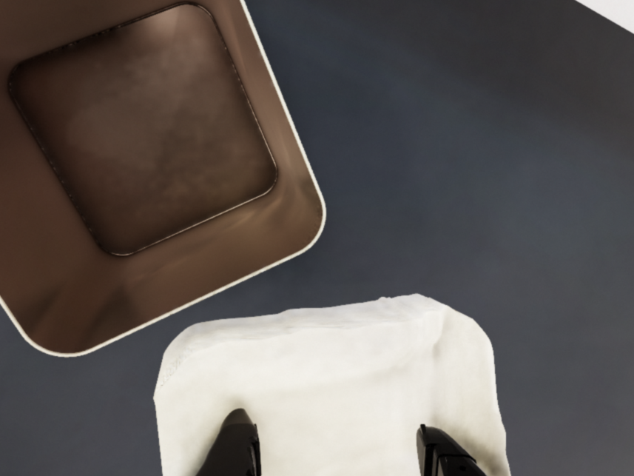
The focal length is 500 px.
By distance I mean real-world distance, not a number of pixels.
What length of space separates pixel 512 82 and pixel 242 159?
0.385ft

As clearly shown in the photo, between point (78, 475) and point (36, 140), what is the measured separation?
0.446 ft

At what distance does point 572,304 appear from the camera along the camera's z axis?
0.799 feet

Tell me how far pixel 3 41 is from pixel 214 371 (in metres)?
0.107

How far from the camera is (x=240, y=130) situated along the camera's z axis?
18.9 cm

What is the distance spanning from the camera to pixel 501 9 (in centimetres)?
20.0

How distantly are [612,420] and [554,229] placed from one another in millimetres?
120

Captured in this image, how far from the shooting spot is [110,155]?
18.1 centimetres

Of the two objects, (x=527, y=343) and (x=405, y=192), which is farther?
(x=527, y=343)

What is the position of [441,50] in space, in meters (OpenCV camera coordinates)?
(0.050, -0.075, 0.199)

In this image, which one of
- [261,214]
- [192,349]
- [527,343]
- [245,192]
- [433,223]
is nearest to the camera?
[192,349]

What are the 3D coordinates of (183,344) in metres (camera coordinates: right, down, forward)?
(-0.027, 0.022, 0.105)

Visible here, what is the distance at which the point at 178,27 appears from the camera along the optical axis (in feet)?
0.575

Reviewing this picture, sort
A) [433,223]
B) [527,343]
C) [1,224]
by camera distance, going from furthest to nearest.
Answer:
[527,343]
[433,223]
[1,224]

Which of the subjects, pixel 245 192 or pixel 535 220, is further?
pixel 535 220

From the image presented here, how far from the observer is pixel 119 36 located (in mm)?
172

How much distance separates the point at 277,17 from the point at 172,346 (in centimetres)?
12.8

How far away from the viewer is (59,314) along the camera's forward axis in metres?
0.131

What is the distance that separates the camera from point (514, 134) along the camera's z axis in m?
0.215

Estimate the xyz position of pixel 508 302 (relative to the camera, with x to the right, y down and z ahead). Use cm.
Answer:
(9.1, 3.0, 23.5)

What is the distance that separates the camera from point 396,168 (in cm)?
20.7

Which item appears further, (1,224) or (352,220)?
(352,220)

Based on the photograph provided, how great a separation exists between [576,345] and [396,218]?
122 mm
